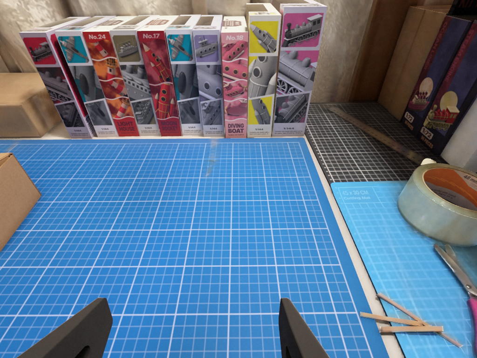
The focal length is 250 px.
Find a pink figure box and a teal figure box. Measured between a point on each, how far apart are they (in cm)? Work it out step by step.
Pink figure box: pixel (233, 118), depth ~ 45.7 cm
Teal figure box: pixel (92, 104), depth ~ 44.7 cm
Offset in the image plane ~ 24.9 cm
Depth offset = 45.7 - 44.7 = 1.0 cm
Distance = sqrt(offset in the image plane**2 + depth offset**2) = sqrt(24.9**2 + 1.0**2) = 24.9 cm
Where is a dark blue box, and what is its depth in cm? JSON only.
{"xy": [455, 25], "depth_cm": 38.0}
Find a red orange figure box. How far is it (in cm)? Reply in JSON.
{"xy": [119, 94], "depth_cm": 43.8}
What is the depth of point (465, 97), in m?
0.366
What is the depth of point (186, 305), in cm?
24.3
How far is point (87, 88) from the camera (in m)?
0.429
